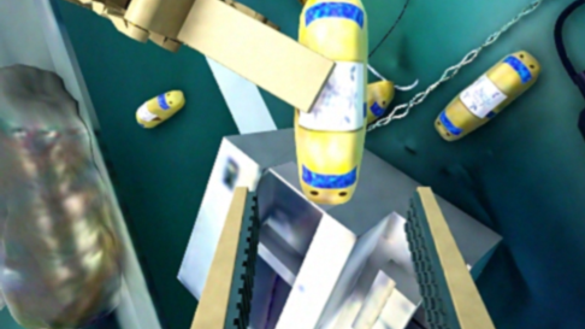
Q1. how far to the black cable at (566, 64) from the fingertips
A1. 0.228 meters.

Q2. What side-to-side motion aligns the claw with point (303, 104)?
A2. 0.010 meters left.

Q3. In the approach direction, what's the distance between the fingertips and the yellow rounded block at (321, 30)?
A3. 0.041 meters.

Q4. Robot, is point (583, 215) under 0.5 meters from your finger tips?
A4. Yes.

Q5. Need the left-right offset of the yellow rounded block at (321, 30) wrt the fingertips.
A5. 0.003 meters left.

